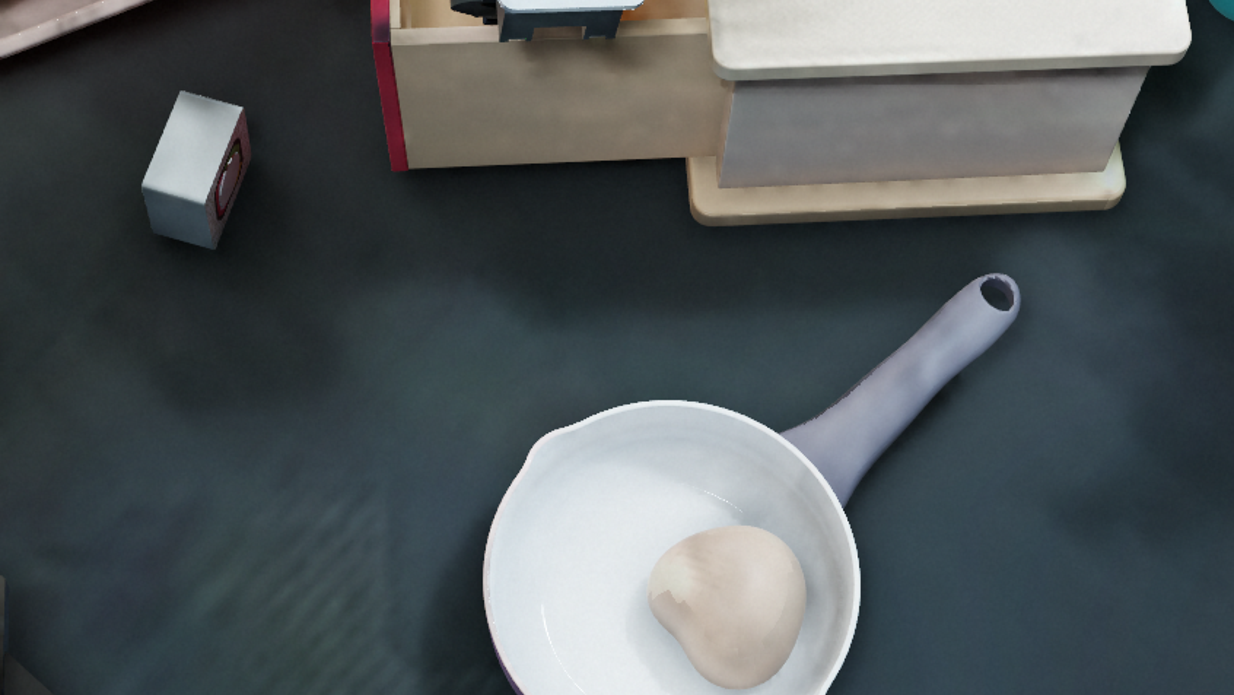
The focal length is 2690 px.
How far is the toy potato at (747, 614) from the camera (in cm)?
82.9
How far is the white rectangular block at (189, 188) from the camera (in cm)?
92.8
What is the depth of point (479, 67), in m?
0.83
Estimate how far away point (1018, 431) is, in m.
0.88
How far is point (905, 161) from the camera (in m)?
0.89
